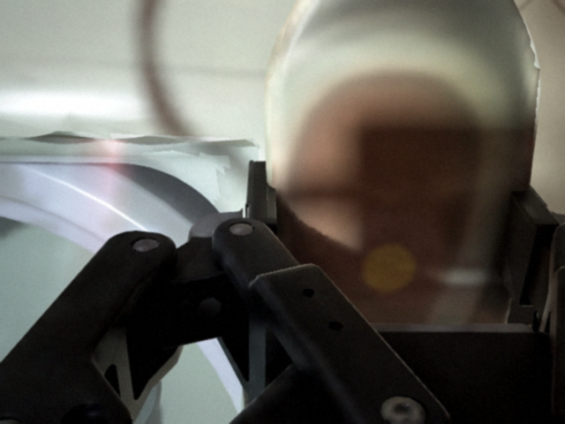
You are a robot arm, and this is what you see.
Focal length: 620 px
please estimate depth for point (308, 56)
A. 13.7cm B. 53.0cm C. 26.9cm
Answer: A. 13.7cm
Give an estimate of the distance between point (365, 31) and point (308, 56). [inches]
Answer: 0.5in
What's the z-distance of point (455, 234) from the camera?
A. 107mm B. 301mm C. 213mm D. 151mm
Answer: D. 151mm
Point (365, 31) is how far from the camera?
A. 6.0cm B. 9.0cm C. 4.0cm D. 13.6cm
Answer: D. 13.6cm
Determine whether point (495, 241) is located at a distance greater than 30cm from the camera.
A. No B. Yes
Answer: A. No
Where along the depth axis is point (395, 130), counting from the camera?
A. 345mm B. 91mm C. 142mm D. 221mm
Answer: C. 142mm
